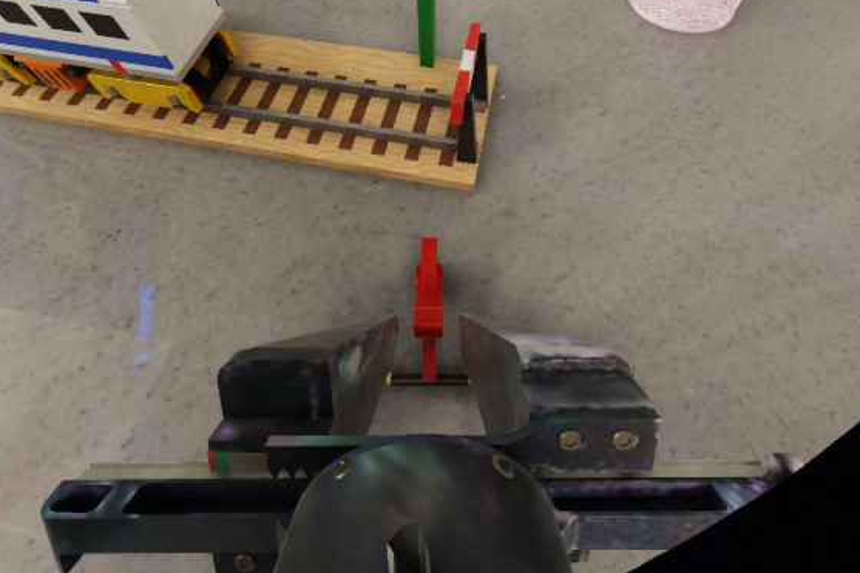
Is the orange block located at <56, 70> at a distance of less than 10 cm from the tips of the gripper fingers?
No
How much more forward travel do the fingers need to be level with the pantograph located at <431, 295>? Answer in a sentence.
The forward distance from the fingertips along the tool axis to the pantograph located at <431, 295> is 0.011 m.
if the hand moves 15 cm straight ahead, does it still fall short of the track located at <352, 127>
No
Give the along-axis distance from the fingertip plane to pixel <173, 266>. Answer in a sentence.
Projected onto the approach axis, the distance from the fingertips to pixel <173, 266> comes to 0.055 m.
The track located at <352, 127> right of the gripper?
No
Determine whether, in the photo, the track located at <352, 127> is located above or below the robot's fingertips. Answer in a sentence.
In the photo, the track located at <352, 127> is above the robot's fingertips.
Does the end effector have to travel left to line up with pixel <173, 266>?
Yes
